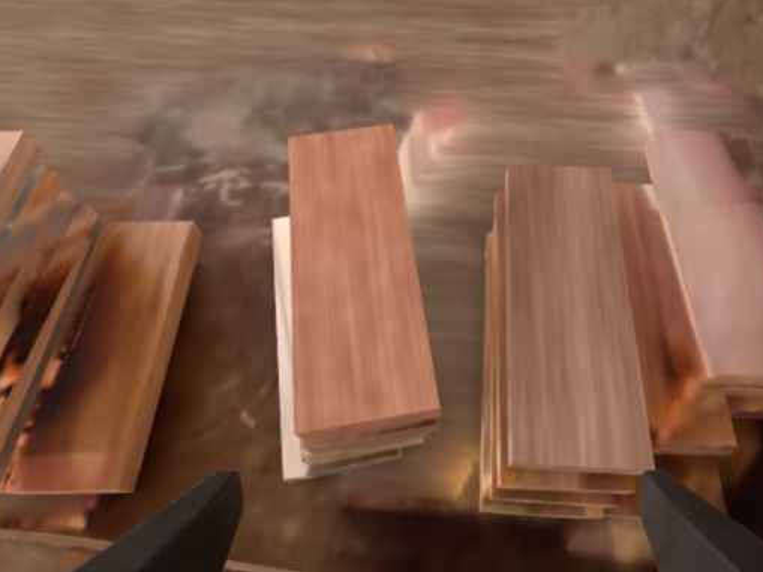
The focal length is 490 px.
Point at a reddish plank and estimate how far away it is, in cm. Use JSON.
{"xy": [362, 237], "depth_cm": 29.4}
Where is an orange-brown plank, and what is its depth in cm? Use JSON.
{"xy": [126, 283], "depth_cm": 36.8}
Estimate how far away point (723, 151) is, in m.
0.38
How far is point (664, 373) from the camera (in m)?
0.31
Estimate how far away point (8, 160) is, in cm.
32.7
